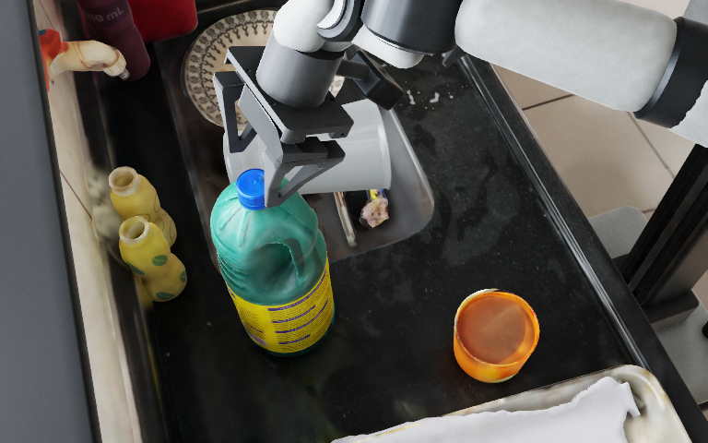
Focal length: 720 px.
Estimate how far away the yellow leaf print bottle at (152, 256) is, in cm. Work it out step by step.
Physical span ≈ 4.9 cm
Opposite edges: (133, 270), (169, 245)
Span in pixels = √((169 − 133)² + (270 − 245)²) = 44 px
Depth = focal length × physical span ÷ span in pixels = 720 × 4.9 ÷ 44 = 80.2 cm
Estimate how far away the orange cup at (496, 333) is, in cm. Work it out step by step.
Physical span ≈ 10.6 cm
Opposite edges: (496, 289), (496, 383)
Span in pixels = 383 − 289 = 94 px
Depth = focal length × physical span ÷ span in pixels = 720 × 10.6 ÷ 94 = 81.2 cm
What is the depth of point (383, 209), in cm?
111.8
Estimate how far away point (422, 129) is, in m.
1.030
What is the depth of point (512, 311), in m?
0.817
